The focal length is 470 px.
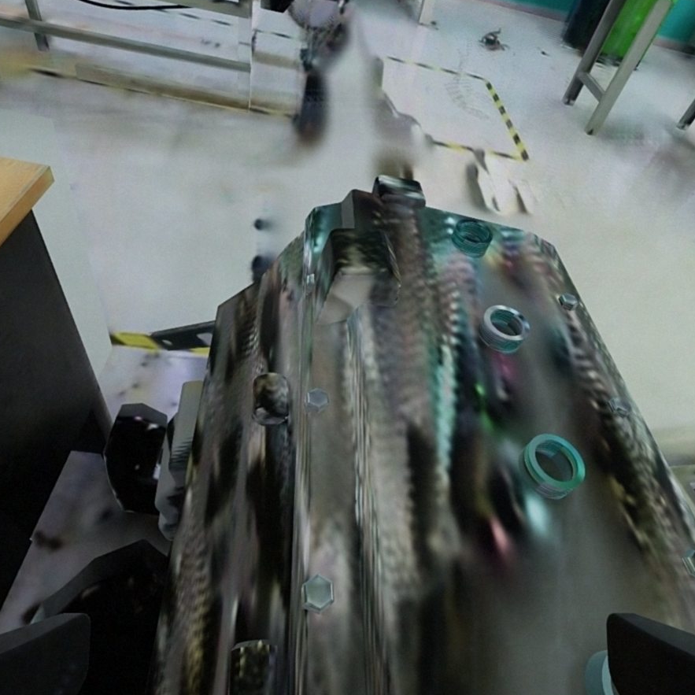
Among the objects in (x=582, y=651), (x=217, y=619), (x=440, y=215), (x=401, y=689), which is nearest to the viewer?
(x=401, y=689)

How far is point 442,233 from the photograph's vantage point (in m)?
0.317

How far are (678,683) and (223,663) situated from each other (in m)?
0.203

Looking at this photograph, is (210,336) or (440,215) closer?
(440,215)

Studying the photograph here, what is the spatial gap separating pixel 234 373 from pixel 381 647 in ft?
0.702

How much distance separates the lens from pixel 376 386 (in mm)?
215

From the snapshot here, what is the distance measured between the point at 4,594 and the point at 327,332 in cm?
78.5

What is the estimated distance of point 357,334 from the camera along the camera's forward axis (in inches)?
9.38

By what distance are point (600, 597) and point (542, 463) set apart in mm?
56

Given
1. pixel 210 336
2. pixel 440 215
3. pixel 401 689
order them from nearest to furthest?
pixel 401 689 < pixel 440 215 < pixel 210 336

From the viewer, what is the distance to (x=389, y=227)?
0.987ft

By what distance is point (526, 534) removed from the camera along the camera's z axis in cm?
19.2

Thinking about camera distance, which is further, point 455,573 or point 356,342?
point 356,342

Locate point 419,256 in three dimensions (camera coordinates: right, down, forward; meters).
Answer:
(0.045, -0.057, 0.291)

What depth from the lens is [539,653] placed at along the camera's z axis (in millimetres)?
164

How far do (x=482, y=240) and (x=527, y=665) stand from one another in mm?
242

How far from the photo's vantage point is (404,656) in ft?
0.494

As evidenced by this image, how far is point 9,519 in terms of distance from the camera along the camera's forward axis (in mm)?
703

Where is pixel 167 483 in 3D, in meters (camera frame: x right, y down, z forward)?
(-0.142, 0.107, 0.377)

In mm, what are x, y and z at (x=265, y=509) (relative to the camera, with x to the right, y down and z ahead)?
(-40, 79, 232)

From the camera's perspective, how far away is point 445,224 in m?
0.325

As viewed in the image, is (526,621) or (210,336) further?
(210,336)

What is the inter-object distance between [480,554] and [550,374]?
12.1 centimetres
